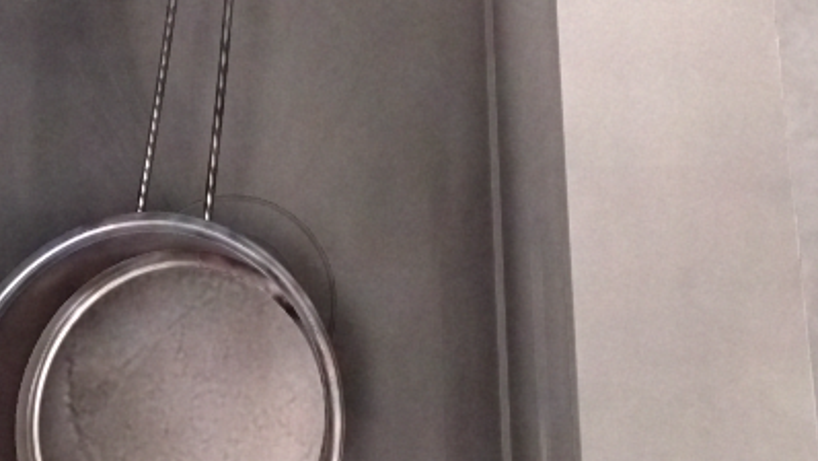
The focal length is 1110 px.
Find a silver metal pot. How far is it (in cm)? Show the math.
Location: (204, 373)
Endpoints: (46, 242), (345, 414)
Size in the image = √((345 − 46)² + (414 − 242)²) = 345 px
True size ≈ 8.6 cm
Depth = focal length × true size ÷ size in the image = 1110 × 8.6 ÷ 345 = 27.7 cm
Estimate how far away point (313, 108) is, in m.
0.305
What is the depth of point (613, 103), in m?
0.234
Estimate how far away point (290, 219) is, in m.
0.298
